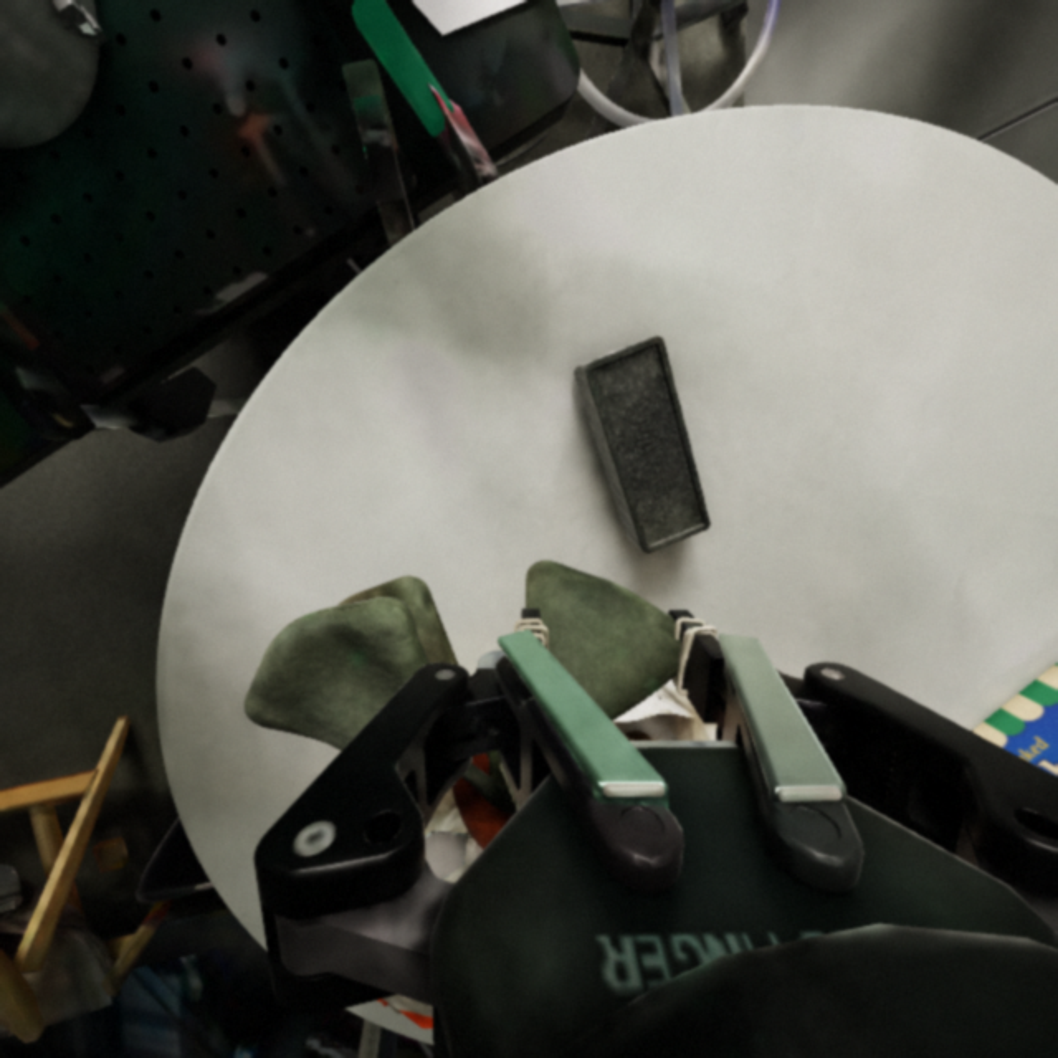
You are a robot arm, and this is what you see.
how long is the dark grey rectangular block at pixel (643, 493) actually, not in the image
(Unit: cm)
My estimate is 12.5 cm.
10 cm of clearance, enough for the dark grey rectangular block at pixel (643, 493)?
Yes.
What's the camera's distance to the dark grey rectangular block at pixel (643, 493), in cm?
Somewhere near 27.4 cm.
